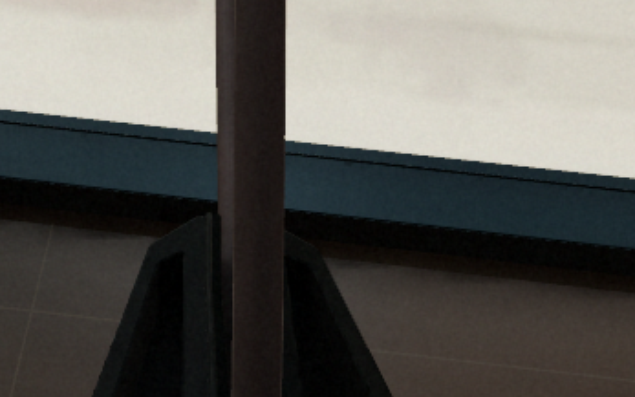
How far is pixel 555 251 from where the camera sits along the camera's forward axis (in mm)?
1224

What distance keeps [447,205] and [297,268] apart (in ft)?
3.640

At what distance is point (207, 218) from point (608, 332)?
45.53 inches

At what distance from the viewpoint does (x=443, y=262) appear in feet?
4.080

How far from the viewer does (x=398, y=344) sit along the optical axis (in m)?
1.179

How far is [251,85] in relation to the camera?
0.072 metres

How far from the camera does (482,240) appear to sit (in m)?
1.216

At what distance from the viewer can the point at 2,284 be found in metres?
1.168

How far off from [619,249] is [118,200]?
58.0 cm

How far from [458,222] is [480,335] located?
0.433ft

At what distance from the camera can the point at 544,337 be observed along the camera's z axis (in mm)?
1204

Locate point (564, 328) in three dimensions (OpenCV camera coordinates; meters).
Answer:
(0.281, 0.149, 1.213)

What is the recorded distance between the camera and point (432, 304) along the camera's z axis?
1213 millimetres

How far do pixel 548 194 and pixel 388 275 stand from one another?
0.683ft

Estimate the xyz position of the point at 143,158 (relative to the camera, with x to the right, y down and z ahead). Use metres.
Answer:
(-0.208, -0.048, 1.214)

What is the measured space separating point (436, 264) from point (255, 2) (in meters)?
1.183

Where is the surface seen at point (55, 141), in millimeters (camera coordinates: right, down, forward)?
(-317, -69, 1215)

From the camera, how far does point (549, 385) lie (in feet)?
3.840
